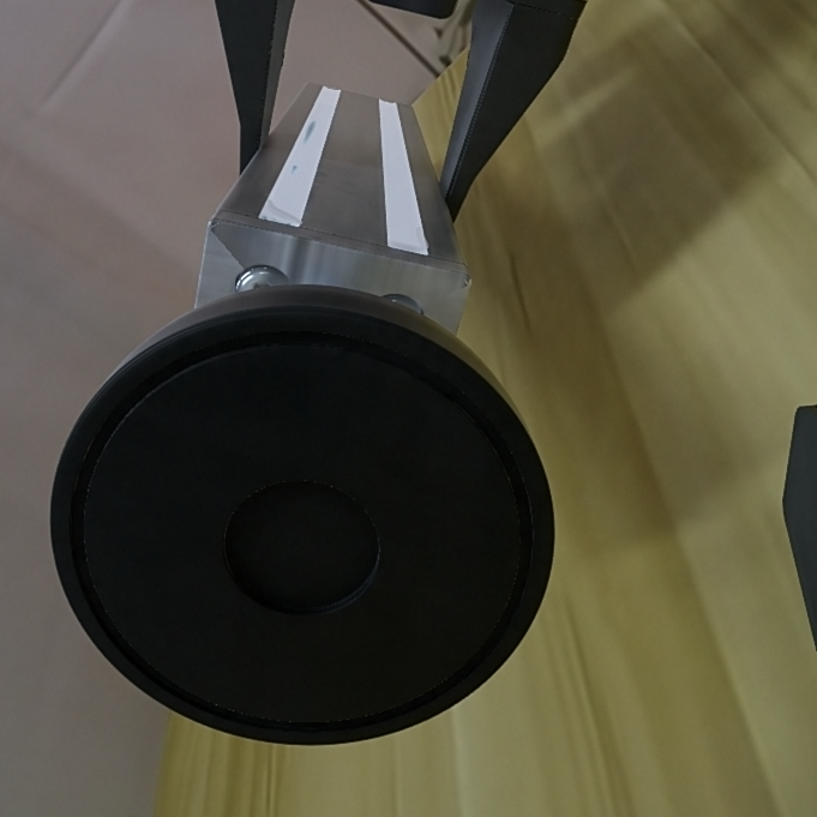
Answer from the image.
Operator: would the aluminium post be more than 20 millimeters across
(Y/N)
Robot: Y
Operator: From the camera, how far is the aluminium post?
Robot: 100 millimeters
